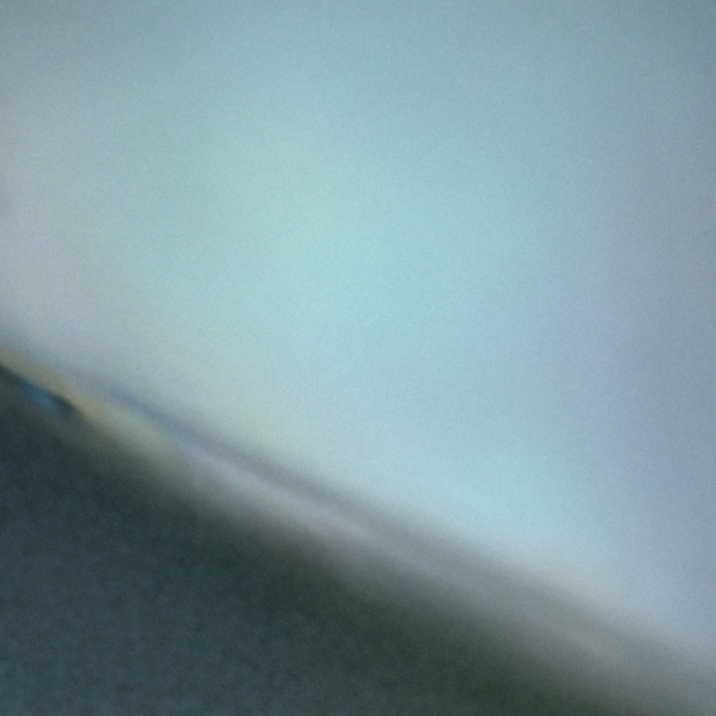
Query: what is distance of pixel (90,130) to the camera
Result: Relative to the camera, pixel (90,130) sits at a depth of 39.6cm.
Query: From where this photo was taken, how far away is pixel (319,130)?
Result: In camera coordinates, pixel (319,130) has a depth of 33.8cm.
Query: Of the two, pixel (200,608) and pixel (270,353), which is closest to the camera?
Result: Between pixel (200,608) and pixel (270,353), the one that comes first in depth is pixel (270,353).
